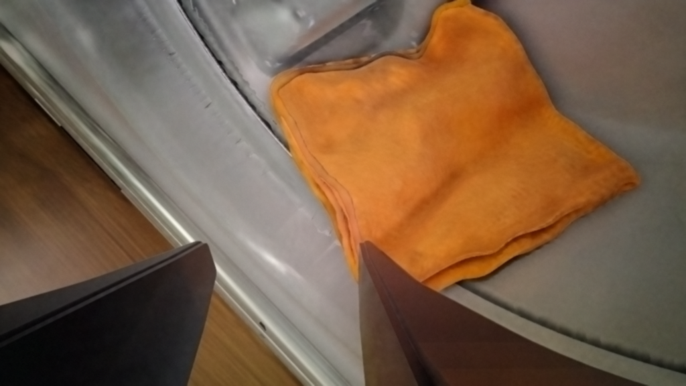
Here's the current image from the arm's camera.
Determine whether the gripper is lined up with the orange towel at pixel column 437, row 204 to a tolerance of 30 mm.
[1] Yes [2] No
2
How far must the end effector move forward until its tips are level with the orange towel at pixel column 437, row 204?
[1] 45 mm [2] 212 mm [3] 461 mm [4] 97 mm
1
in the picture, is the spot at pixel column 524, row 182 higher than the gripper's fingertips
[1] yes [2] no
1
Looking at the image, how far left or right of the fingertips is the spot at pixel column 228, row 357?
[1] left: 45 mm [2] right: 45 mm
1
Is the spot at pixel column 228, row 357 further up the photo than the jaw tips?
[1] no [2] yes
1
